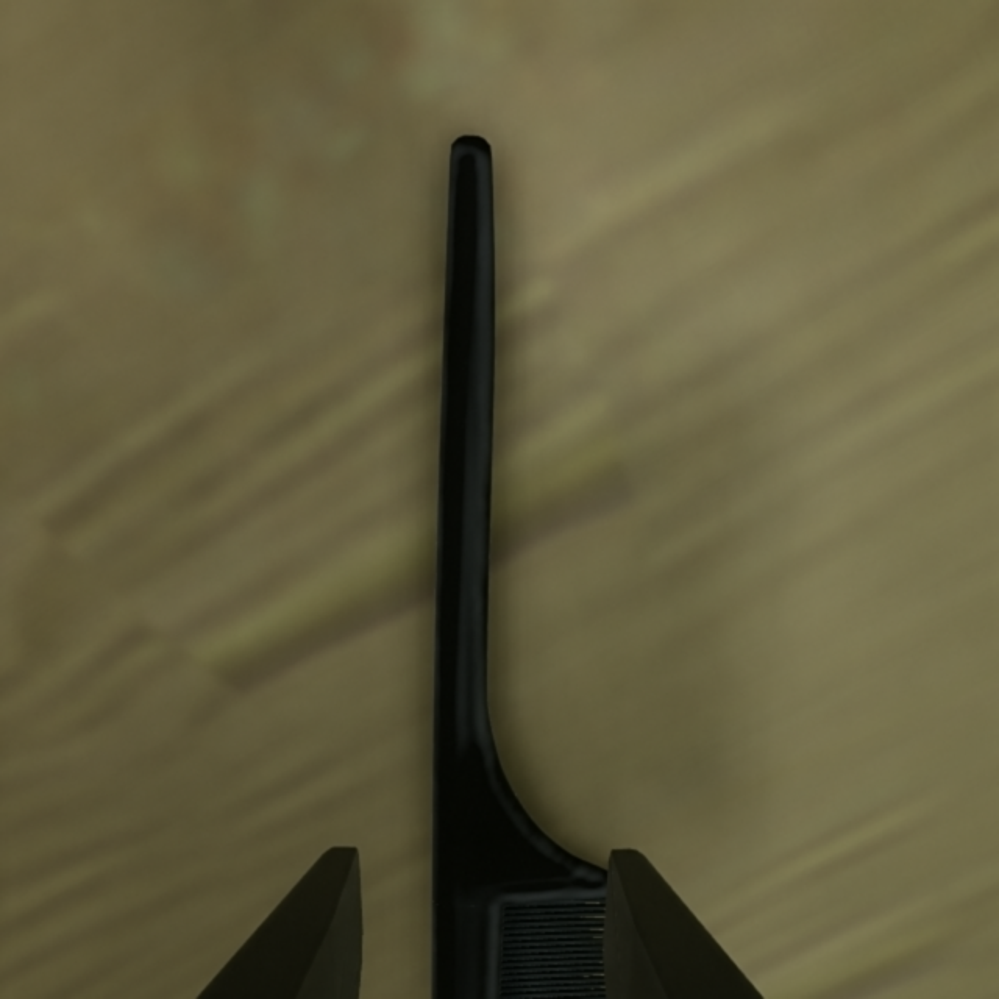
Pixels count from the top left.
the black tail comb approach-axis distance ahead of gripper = 2.6 cm
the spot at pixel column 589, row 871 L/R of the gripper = Right
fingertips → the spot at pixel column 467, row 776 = 2.8 cm
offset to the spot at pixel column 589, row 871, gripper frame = 1.4 cm to the right, 2.4 cm down and 2.9 cm forward
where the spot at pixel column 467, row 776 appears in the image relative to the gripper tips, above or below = Above
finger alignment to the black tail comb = 0.1 cm to the left and 3.1 cm down
